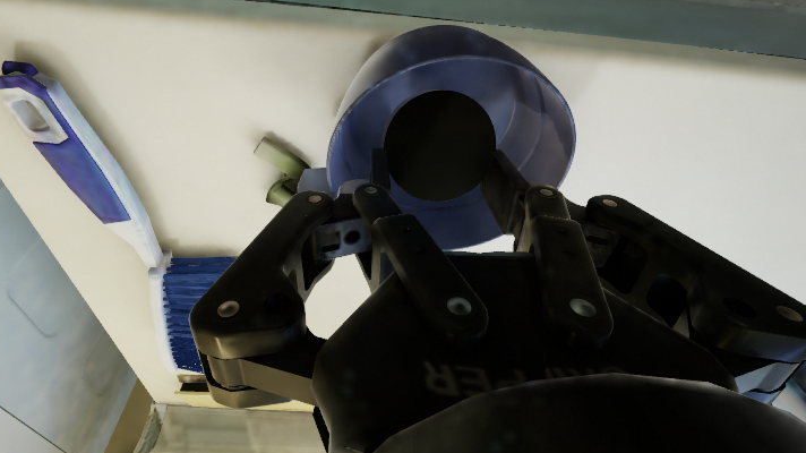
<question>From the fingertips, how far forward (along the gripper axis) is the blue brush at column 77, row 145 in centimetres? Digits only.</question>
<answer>2.7</answer>
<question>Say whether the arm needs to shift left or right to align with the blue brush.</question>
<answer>left</answer>
